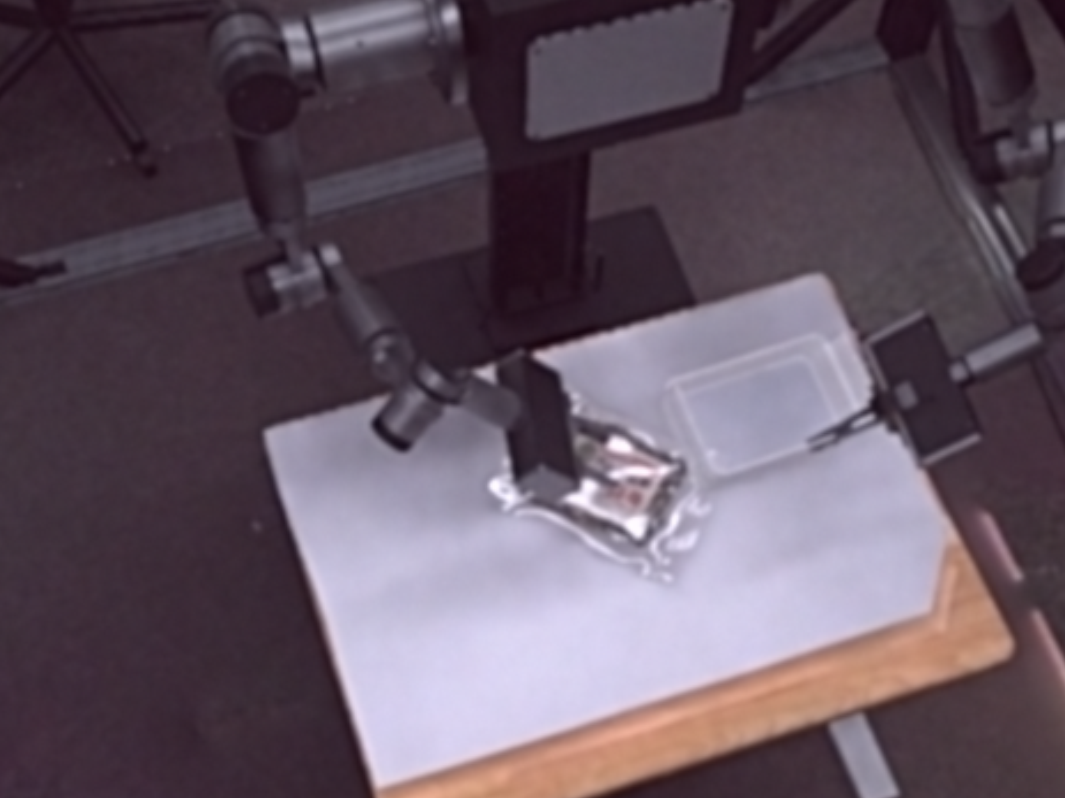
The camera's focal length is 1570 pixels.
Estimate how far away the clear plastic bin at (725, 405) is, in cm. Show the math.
Real size ≈ 24.0 cm
Edge pixels: (676, 440), (866, 375)
Size in the image = √((866 − 676)² + (440 − 375)²) = 201 px
Depth = focal length × real size / size in the image = 1570 × 24.0 / 201 = 187.5 cm
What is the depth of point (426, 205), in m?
2.95
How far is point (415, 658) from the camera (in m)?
1.88
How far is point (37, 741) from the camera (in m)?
2.51
